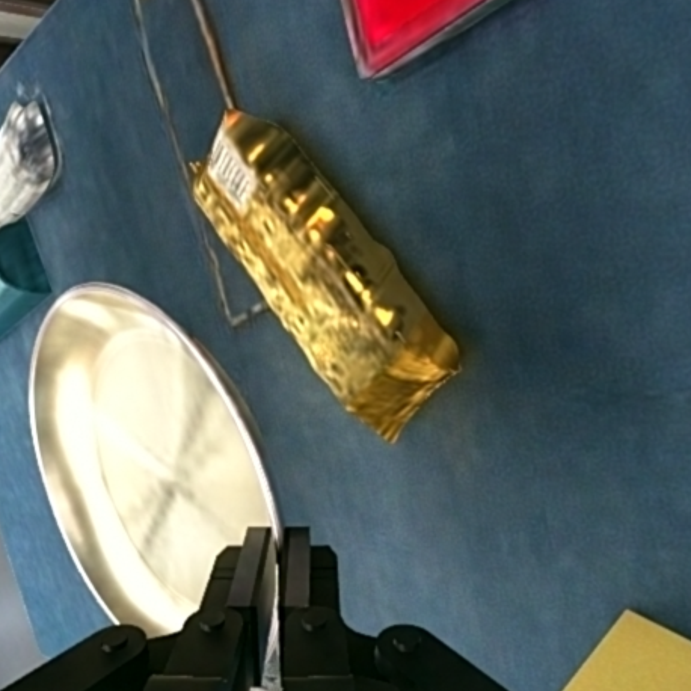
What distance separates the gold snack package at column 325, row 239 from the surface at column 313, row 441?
Between the gold snack package at column 325, row 239 and the surface at column 313, row 441, the distance is 13.4 centimetres.
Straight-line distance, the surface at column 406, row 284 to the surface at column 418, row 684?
Straight-line distance, the surface at column 406, row 284 to the surface at column 418, row 684: 22.8 centimetres.
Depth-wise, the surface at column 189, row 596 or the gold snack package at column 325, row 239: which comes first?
Of the surface at column 189, row 596 and the gold snack package at column 325, row 239, nearest the camera position is the surface at column 189, row 596.
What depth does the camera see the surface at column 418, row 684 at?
The scene depth at the surface at column 418, row 684 is 10.9 centimetres.
